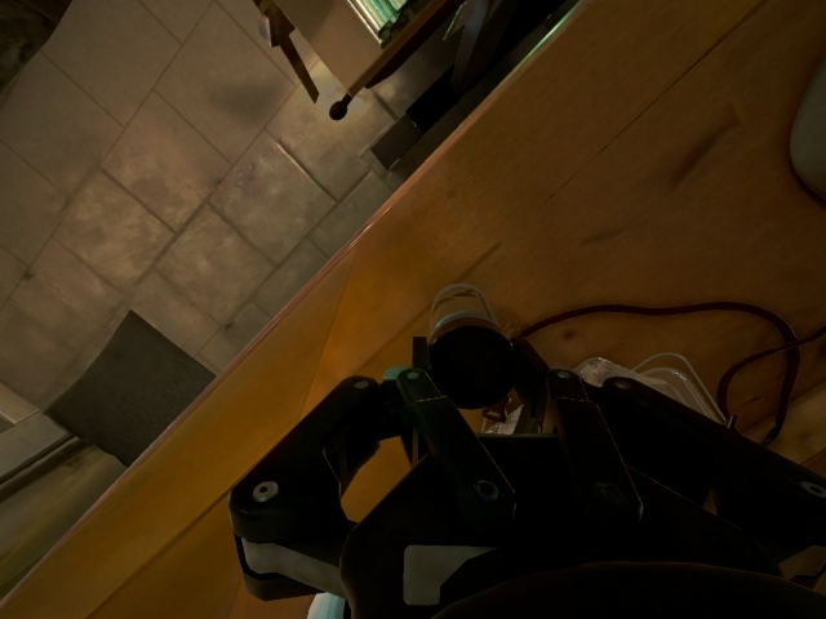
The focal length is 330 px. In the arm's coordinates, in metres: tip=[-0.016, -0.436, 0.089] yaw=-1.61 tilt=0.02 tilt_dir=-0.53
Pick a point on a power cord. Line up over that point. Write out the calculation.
Power cord: pixel (767, 440)
Going straight down, the gripper lands at: (450, 310)
Error right in the image ≈ 0.290 m
Error up in the image ≈ -0.125 m
Image right, in the arm's axes = (cos(yaw), sin(yaw)) = (cos(-1.61), sin(-1.61)) = (-0.039, -0.999)
Image up, in the arm's axes = (-sin(yaw), cos(yaw)) = (0.999, -0.039)
Move = error right × image right + error up × image up = 0.290 × (-0.039, -0.999) + (-0.125) × (0.999, -0.039) = (-0.136, -0.285) m
New position = tip + move = (-0.016, -0.436) + (-0.136, -0.285) = (-0.152, -0.721) m
Distance to move = √((-0.136)² + (-0.285)²) = 0.316 m
Lined up before moving (within 0.02 m)? 0.316 ≥ 0.02, so no
